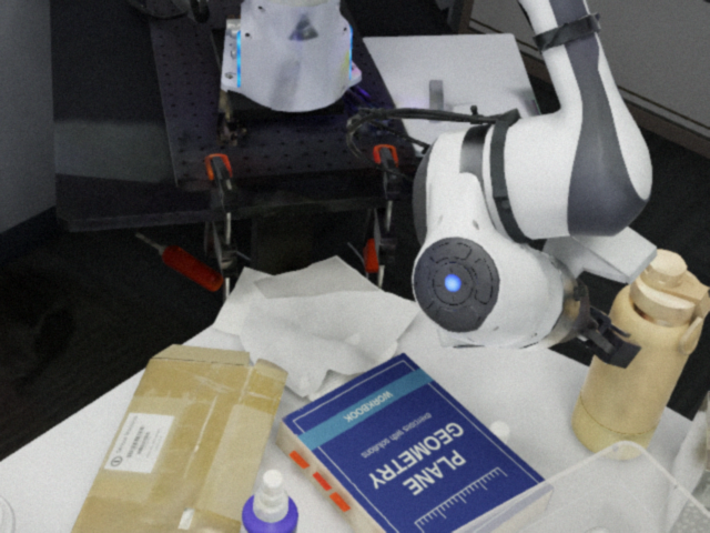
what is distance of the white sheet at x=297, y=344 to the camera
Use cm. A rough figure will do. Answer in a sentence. In this image, the depth of the white sheet at x=297, y=344 is roughly 124cm.
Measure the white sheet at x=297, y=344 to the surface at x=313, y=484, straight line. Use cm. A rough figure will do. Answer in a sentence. The distance separating the white sheet at x=297, y=344 and the surface at x=313, y=484 is roughly 20cm.
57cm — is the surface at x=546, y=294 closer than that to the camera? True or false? false
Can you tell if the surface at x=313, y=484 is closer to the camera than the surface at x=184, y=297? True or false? true
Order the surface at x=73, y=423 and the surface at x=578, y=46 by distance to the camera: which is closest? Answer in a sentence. Depth-wise, of the surface at x=73, y=423 and the surface at x=578, y=46, the nearer is the surface at x=578, y=46.
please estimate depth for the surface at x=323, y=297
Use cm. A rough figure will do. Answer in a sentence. The camera's distance to the surface at x=323, y=297 comes out to 129cm.
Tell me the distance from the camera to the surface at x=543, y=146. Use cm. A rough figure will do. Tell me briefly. The depth at the surface at x=543, y=146 is 77cm.
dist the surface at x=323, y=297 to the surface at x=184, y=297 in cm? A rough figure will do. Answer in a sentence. Measured in 3D, the distance from the surface at x=323, y=297 to the surface at x=184, y=297 is 109cm.
